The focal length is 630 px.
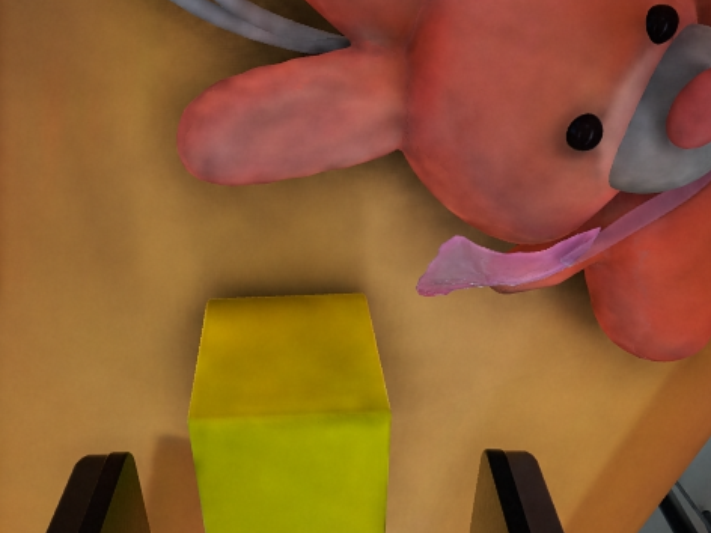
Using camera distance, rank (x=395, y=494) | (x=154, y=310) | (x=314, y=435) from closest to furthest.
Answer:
(x=314, y=435) < (x=154, y=310) < (x=395, y=494)

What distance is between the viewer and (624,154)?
0.219 feet

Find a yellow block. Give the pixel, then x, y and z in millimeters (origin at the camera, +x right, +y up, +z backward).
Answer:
[308,374], at (-7, -15, -89)

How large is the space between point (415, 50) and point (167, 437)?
3.55 inches

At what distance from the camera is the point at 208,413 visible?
0.082 meters

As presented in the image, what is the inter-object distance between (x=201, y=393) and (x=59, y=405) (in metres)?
0.049

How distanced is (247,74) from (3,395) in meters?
0.088

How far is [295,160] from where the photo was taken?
6.8 cm

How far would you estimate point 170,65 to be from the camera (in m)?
0.090

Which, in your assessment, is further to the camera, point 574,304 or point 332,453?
point 574,304

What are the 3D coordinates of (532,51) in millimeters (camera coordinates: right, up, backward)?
(17, 20, -62)

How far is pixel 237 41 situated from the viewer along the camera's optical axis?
8.9 cm

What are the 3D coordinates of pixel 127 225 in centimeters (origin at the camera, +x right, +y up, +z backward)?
(-3.7, 0.7, -10.1)

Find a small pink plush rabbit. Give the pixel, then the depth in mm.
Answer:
(642, 151), 66 mm

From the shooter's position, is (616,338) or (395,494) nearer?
(616,338)

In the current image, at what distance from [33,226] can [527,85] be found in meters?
0.079

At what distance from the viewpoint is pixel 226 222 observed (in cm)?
10.2

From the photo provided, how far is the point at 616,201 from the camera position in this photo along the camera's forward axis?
8.4 centimetres

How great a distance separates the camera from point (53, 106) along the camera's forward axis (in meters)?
0.092
